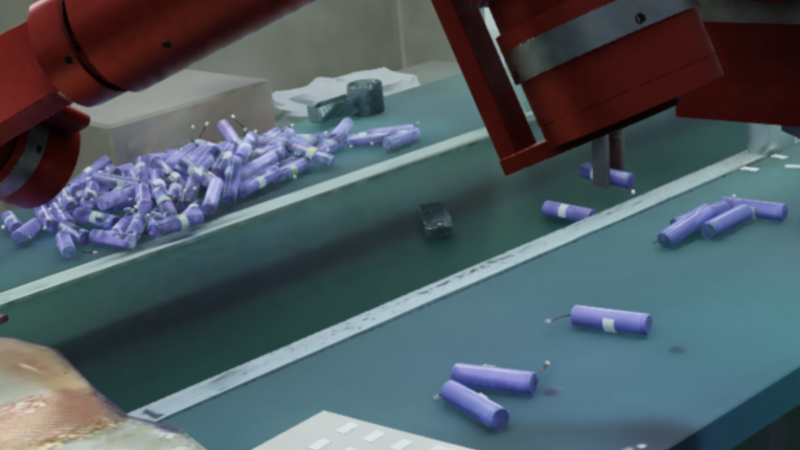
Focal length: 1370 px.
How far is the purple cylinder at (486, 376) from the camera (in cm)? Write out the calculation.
Physical size ≈ 6.9 cm
Opposite edges: (450, 372), (537, 383)
Apparent size = √((537 - 450)² + (383 - 372)²) = 88 px
Distance from the camera = focal length × physical size / apparent size = 1370 × 6.9 / 88 = 107.4 cm
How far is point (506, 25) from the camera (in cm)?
54.2
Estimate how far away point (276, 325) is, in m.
1.367
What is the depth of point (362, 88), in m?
2.132
